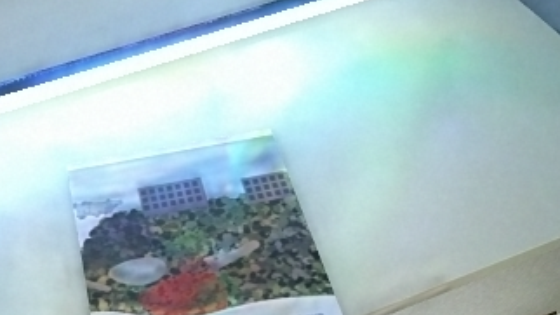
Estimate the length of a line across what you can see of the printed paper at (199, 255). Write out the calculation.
Physical size: about 21.8 cm
Endpoints: (85, 278), (311, 233)
Size in pixels = sqrt((311 - 85)^2 + (278 - 233)^2) = 230 px
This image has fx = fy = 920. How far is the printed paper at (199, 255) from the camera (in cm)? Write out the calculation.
Depth = focal length * physical size / size in pixels = 920 * 21.8 / 230 = 87.2 cm
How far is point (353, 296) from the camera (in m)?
0.835
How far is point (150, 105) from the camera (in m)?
1.024
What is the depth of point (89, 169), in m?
0.956
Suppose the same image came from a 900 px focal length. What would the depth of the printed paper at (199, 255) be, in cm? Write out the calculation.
Depth = focal length * physical size / size in pixels = 900 * 21.8 / 230 = 85.3 cm
